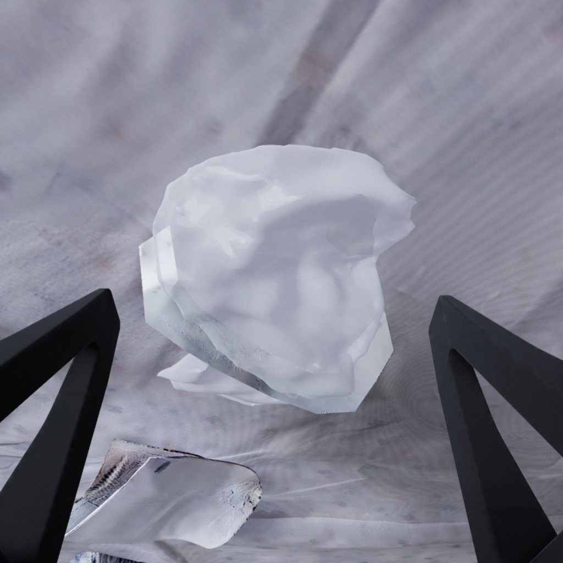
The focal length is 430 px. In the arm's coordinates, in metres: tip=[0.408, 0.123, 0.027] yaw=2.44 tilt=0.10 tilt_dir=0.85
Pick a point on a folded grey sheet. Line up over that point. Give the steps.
Folded grey sheet: at (130, 474)
Going straight down, the gripper lands at: (276, 260)
Gap right in the picture ≈ -0.078 m
Gap up in the picture ≈ -0.151 m
Picture right, in the arm's axes = (cos(yaw), sin(yaw)) = (cos(2.44), sin(2.44)) = (-0.764, 0.645)
Picture up, in the arm's axes = (-sin(yaw), cos(yaw)) = (-0.645, -0.764)
Move = gap right · picture right + gap up · picture up = -0.078 · (-0.764, 0.645) + (-0.151) · (-0.645, -0.764) = (0.157, 0.065) m
Goal = tip + move = (0.408, 0.123) + (0.157, 0.065) = (0.565, 0.188) m
Length of the move = √(0.157² + 0.065²) = 0.170 m
Lined up before the move (within 0.02 m)? 0.170 ≥ 0.02, so no
